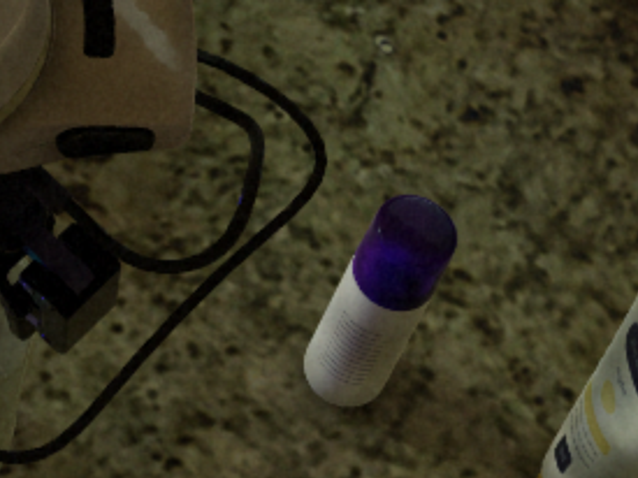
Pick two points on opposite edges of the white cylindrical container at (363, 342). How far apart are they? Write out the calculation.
Real size: about 3.4 cm
Opposite edges: (320, 321), (396, 359)
Apparent size = sqrt((396 - 320)^2 + (359 - 321)^2) = 85 px
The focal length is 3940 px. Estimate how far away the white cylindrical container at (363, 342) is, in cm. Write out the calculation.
Distance = focal length * real size / apparent size = 3940 * 3.4 / 85 = 157.6 cm
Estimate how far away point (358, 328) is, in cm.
155.9
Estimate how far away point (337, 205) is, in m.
1.656
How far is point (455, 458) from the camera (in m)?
1.617
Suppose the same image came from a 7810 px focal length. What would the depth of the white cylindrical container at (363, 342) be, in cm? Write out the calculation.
Distance = focal length * real size / apparent size = 7810 * 3.4 / 85 = 312.4 cm
